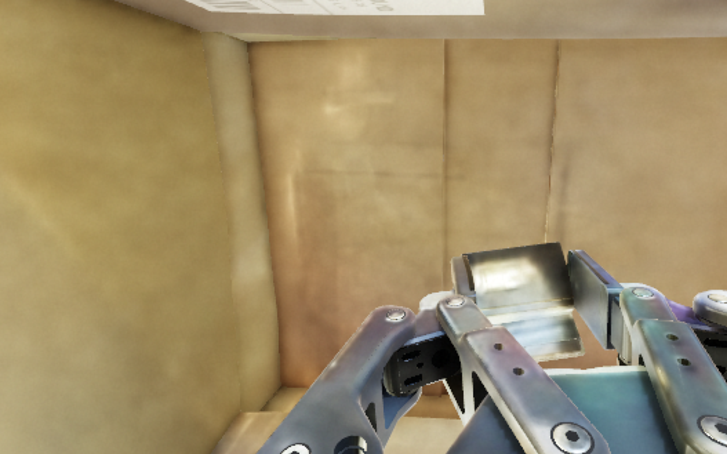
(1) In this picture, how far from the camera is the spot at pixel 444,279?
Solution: The photo places the spot at pixel 444,279 at a depth of 0.379 m.
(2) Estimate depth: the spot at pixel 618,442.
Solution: The range from the camera to the spot at pixel 618,442 is 0.067 m.
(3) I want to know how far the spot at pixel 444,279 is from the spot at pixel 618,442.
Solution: The estimated distance from the spot at pixel 618,442 to the spot at pixel 444,279 is 0.314 m.
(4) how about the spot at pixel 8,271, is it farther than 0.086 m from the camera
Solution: yes
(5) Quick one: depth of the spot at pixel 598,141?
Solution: From the lens, the spot at pixel 598,141 is about 0.302 m away.
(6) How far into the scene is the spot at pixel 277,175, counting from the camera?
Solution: The photo places the spot at pixel 277,175 at a depth of 0.390 m.
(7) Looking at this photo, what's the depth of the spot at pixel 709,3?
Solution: Along the camera's viewing axis, the spot at pixel 709,3 is 0.150 m out.
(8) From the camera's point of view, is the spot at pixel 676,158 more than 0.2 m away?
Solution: yes
